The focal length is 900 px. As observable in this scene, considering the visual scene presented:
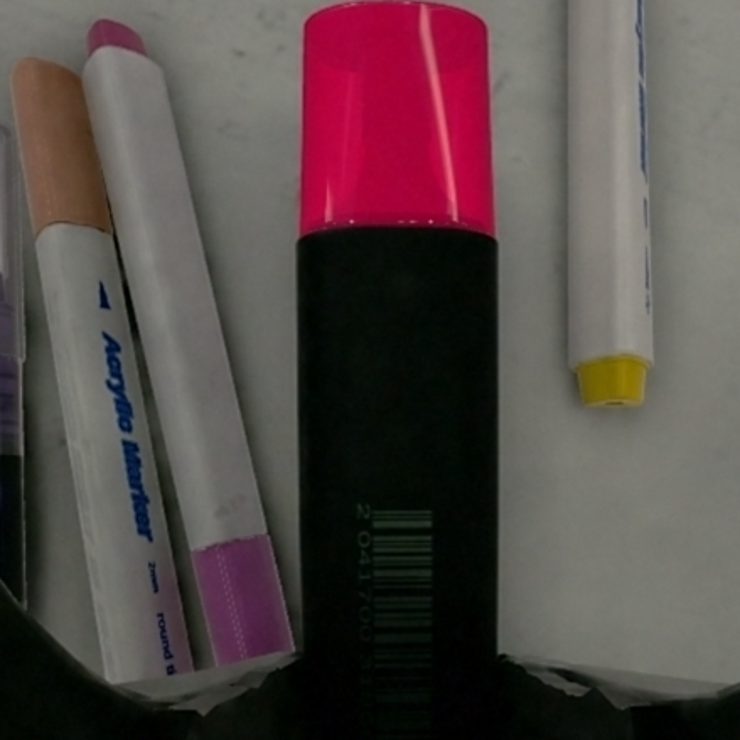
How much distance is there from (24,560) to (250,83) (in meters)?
0.09

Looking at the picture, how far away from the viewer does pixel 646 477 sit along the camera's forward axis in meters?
0.16

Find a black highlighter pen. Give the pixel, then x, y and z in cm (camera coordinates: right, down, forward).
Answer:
(422, 346), at (0.7, -0.3, 11.5)

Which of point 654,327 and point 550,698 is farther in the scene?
point 654,327

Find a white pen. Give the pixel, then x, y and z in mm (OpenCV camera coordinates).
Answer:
[69,260], at (-50, -18, 153)

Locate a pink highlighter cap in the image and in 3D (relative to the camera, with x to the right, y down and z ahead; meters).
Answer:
(420, 137), at (0.007, -0.030, 0.120)

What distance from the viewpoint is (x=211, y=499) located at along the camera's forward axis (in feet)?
0.47

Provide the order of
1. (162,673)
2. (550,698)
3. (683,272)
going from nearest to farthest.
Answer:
1. (550,698)
2. (162,673)
3. (683,272)

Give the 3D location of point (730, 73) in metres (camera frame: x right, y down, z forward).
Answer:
(0.066, -0.054, 0.169)

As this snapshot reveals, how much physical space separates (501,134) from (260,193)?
0.149 feet

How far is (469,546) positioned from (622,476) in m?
0.05

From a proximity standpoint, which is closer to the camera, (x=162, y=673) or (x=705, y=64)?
(x=162, y=673)

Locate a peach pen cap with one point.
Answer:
[78,182]

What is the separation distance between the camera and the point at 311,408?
0.382 ft

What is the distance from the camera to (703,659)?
14.9cm

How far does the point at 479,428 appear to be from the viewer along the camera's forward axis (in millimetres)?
116

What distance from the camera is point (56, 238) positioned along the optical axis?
153 millimetres

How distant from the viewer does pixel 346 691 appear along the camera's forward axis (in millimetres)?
109

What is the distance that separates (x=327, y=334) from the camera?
117 mm

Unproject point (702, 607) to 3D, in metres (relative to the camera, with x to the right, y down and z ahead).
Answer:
(0.057, 0.041, 0.151)

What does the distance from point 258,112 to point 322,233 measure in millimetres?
62
